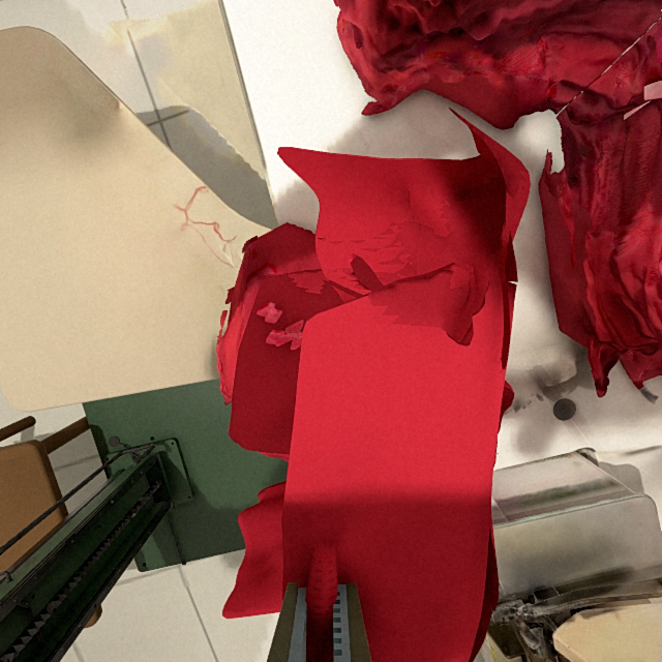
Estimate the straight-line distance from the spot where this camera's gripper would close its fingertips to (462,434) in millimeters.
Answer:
76

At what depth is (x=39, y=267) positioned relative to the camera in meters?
0.735

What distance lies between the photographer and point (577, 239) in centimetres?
38.0

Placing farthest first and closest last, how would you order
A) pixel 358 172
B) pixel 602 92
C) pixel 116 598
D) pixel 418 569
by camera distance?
pixel 116 598 > pixel 602 92 > pixel 358 172 > pixel 418 569

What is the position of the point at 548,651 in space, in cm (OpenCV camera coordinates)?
(20.1, 29.5, 37.2)

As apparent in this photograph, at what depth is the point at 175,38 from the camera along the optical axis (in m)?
1.137

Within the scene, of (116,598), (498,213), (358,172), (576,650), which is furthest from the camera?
(116,598)

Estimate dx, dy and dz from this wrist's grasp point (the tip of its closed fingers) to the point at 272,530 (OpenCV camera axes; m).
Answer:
(-0.039, 0.050, 0.161)

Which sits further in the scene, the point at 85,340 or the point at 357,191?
the point at 85,340

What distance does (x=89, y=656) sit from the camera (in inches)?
55.06

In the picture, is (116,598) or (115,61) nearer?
(115,61)

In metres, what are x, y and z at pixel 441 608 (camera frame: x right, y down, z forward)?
(0.036, 0.090, 0.131)

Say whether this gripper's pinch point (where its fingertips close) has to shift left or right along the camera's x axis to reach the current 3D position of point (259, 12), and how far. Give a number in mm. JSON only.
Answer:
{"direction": "left", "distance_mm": 73}

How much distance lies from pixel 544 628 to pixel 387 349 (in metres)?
0.396

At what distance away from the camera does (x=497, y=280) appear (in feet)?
0.495

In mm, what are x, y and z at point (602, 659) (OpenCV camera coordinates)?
(212, 257, 315)

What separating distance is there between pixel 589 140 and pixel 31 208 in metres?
0.849

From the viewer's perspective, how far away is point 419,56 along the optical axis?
365 millimetres

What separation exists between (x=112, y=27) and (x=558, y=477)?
1.504m

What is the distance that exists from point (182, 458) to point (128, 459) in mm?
133

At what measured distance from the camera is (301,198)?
1.469 ft

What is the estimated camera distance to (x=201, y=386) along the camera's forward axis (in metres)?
1.008

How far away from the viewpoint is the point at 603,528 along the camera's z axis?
0.393 meters

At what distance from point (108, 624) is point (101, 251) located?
1365 millimetres

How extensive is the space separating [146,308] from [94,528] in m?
0.432

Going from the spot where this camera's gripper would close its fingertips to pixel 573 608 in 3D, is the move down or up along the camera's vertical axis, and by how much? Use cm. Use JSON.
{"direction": "down", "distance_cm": 18.9}

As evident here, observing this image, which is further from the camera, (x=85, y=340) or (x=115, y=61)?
(x=115, y=61)
